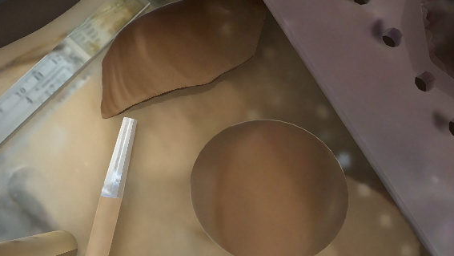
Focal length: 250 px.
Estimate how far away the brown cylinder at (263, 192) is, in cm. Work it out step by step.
Actual span ≈ 4.2 cm
Edge pixels: (189, 192), (348, 192)
Span in pixels = 348 - 189 = 159 px
Depth = focal length · actual span / span in pixels = 250 · 4.2 / 159 = 6.6 cm
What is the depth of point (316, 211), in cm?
6.4
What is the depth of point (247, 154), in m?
0.069
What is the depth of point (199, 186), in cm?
6.8
